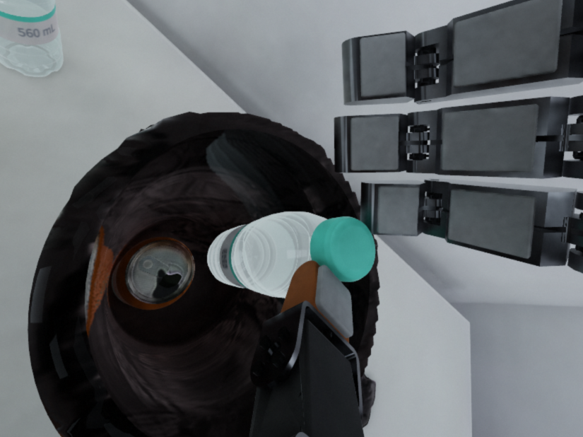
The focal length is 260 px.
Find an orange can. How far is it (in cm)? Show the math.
Pixel: (144, 276)
Opposite edges: (129, 249), (178, 298)
Size in the image = √((178 - 129)² + (298 - 249)²) = 69 px
Real size ≈ 6.3 cm
Distance = focal length × real size / size in the image = 260 × 6.3 / 69 = 23.7 cm
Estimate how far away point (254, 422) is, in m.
0.07
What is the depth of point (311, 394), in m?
0.07
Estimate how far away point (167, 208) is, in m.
0.28
